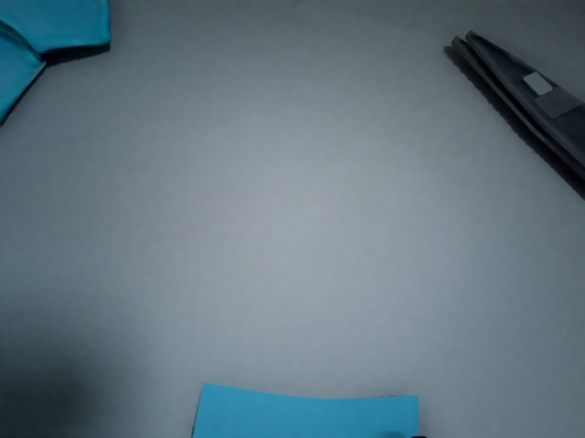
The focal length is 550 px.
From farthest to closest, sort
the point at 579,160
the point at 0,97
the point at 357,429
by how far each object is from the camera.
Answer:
the point at 0,97 > the point at 579,160 > the point at 357,429

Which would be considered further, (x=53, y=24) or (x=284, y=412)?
(x=53, y=24)

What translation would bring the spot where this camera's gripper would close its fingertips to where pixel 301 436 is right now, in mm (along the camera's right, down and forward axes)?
(1, -4, 6)

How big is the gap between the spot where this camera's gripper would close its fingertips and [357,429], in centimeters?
1.5

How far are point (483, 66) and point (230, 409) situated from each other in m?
0.112

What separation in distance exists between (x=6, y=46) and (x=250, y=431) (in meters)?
0.137

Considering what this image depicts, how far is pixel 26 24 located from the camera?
6.56 inches

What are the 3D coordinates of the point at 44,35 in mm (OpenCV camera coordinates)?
(-74, -55, 164)

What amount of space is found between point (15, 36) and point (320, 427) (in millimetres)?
148

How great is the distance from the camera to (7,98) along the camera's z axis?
0.160m

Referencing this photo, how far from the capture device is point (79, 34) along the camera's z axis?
0.166 m

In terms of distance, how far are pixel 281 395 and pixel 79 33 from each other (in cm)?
12.3

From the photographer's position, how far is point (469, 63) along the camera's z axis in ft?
0.509

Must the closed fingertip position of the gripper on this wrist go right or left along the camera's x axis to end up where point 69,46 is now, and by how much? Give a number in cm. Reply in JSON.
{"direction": "left", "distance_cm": 6.8}

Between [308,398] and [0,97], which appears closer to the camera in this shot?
[308,398]

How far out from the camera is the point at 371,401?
0.114 metres

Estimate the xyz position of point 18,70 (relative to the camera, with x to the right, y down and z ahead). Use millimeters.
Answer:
(-82, -45, 164)

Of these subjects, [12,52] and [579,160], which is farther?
[12,52]

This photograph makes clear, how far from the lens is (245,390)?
118 mm

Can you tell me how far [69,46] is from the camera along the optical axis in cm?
16.5

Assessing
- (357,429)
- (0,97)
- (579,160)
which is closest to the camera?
(357,429)

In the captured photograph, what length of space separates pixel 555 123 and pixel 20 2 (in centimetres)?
16.1

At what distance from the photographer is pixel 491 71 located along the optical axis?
15.1 centimetres

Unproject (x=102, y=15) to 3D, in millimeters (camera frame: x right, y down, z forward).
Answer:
(-60, -64, 173)

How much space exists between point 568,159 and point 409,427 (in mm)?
77

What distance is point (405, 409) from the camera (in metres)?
0.112
